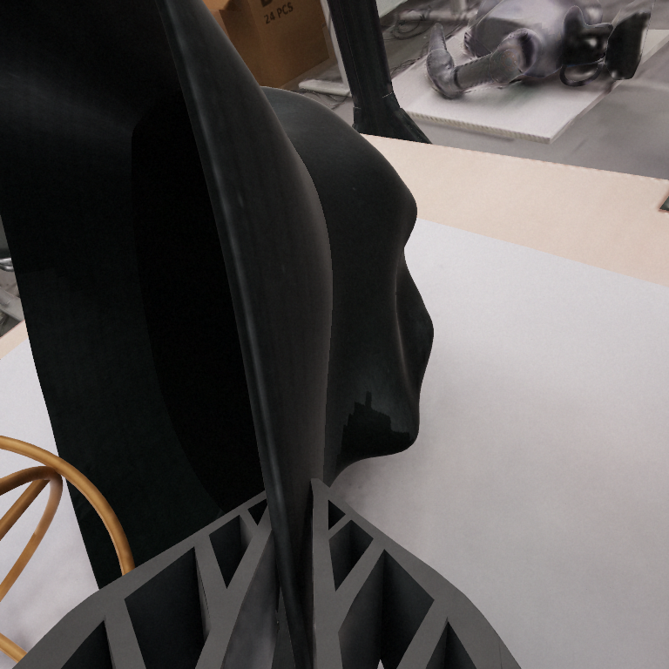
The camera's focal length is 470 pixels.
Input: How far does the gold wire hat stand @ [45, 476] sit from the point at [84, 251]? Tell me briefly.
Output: About 14.1 centimetres apart.
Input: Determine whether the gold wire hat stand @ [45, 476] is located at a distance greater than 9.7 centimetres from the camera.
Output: Yep.
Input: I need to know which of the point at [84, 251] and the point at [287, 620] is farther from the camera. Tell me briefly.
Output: Probably the point at [84, 251].
